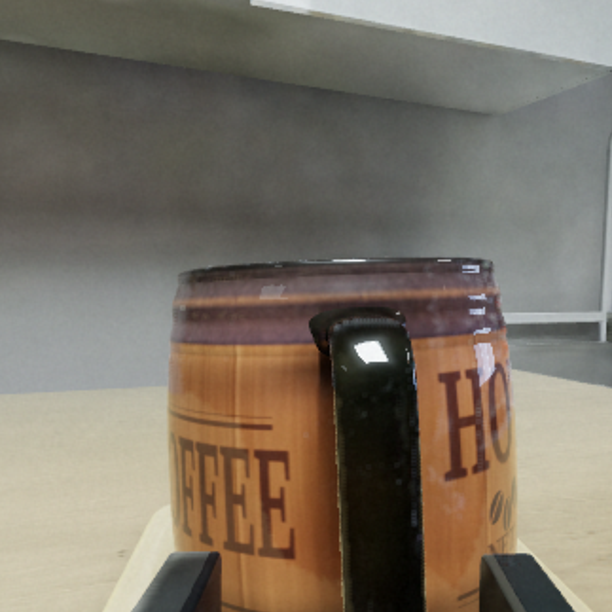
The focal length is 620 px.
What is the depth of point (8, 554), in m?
0.255
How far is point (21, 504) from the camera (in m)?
0.313
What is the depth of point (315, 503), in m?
0.128
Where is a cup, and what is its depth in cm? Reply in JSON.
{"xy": [372, 408], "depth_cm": 10.0}
